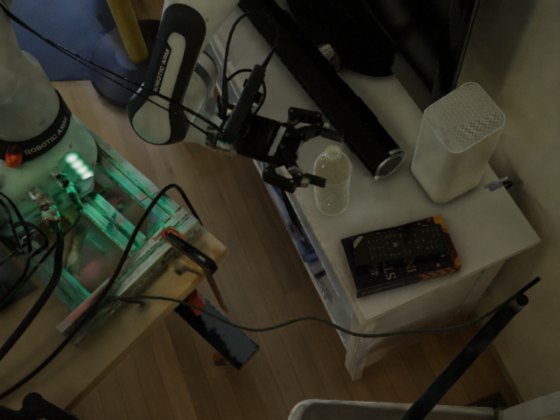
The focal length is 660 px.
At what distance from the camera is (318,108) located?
1354 millimetres

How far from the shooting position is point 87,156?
1079mm

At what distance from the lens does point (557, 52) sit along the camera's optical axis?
1.00 meters

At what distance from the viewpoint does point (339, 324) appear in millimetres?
1643

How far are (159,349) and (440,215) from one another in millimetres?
930

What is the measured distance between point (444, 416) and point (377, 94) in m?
0.64

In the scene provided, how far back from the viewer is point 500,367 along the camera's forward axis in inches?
67.56

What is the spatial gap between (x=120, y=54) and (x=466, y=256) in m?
1.43

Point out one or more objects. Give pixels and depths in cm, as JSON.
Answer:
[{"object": "clear plastic bottle", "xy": [339, 190], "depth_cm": 113.5}, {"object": "black sound bar", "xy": [383, 148], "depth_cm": 121.0}, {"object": "black remote control", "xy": [370, 247], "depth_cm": 115.1}, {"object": "white router", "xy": [468, 145], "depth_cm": 107.1}]

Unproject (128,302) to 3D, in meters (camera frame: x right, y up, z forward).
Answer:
(-0.242, -0.147, 1.055)

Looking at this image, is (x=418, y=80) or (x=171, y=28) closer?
(x=171, y=28)

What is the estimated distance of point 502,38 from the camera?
1.13 meters

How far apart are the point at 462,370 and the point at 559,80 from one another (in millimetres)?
516

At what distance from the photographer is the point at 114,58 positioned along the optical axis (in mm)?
2170

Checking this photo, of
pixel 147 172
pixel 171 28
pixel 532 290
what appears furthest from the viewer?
pixel 147 172

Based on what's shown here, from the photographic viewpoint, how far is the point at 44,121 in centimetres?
95.3

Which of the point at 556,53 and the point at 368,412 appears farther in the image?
the point at 368,412

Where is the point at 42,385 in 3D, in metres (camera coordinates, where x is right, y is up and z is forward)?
(-0.360, -0.266, 1.002)
